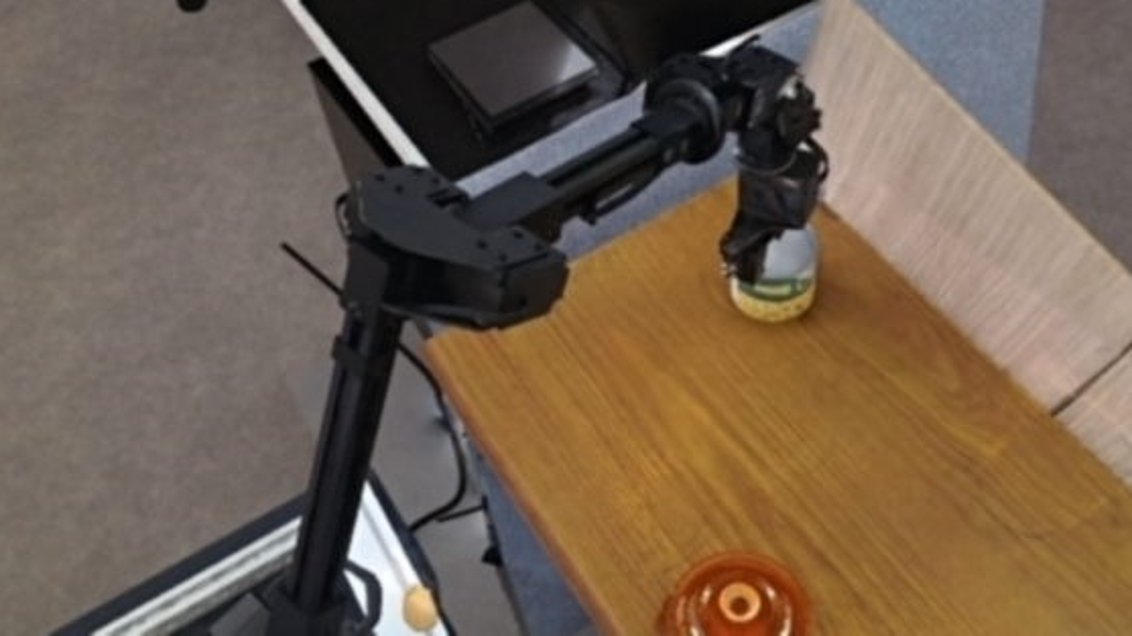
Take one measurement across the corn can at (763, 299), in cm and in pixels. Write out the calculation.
True size ~ 6.0 cm
Opposite edges: (734, 302), (812, 296)
Size in pixels = sqrt((812 - 734)**2 + (302 - 296)**2) = 78 px
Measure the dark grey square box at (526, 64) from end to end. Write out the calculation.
True size ~ 11.7 cm
Opposite edges: (461, 95), (574, 43)
Size in pixels = sqrt((574 - 461)**2 + (95 - 43)**2) = 124 px
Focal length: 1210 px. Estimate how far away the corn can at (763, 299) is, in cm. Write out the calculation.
Depth = focal length * true size / size in pixels = 1210 * 6.0 / 78 = 93.1 cm
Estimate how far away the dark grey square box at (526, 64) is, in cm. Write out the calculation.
Depth = focal length * true size / size in pixels = 1210 * 11.7 / 124 = 114.2 cm
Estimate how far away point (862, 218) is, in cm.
97.0
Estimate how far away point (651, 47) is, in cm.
113.2
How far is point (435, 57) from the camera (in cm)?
112.2
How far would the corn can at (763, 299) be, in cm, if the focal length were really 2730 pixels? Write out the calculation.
Depth = focal length * true size / size in pixels = 2730 * 6.0 / 78 = 210.0 cm
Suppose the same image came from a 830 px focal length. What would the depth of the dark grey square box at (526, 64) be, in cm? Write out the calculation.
Depth = focal length * true size / size in pixels = 830 * 11.7 / 124 = 78.3 cm
